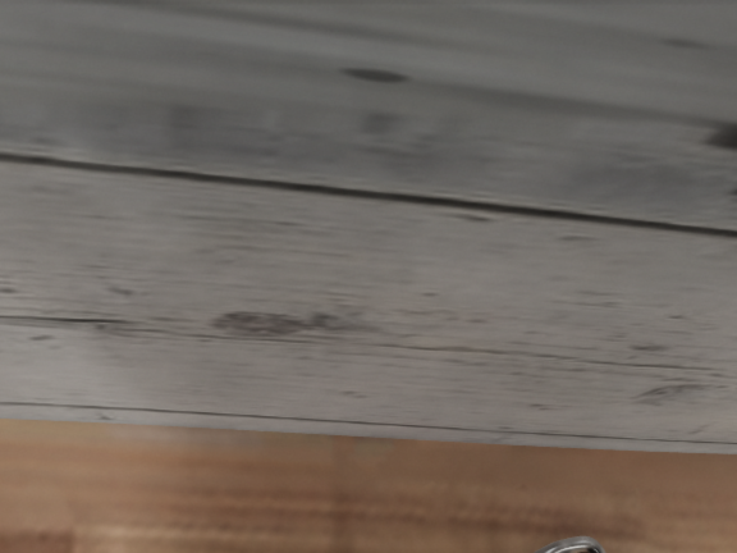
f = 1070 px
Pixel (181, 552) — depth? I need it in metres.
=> Maybe 0.203 m.
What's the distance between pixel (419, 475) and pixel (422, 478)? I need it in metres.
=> Roughly 0.001 m.
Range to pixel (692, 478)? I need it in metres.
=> 0.237 m or so.
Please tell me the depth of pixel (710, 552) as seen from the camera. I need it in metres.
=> About 0.232 m.
